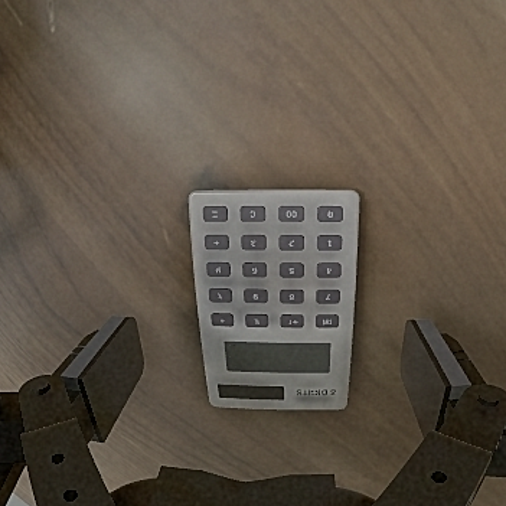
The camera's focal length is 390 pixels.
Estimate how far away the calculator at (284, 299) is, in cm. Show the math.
Physical size ~ 5.4 cm
Edge pixels: (196, 299), (354, 299)
Size in pixels = 354 - 196 = 158 px
Depth = focal length * physical size / size in pixels = 390 * 5.4 / 158 = 13.3 cm
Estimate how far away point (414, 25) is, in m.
0.114
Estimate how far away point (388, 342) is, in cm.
14.5
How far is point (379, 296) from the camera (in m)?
0.140
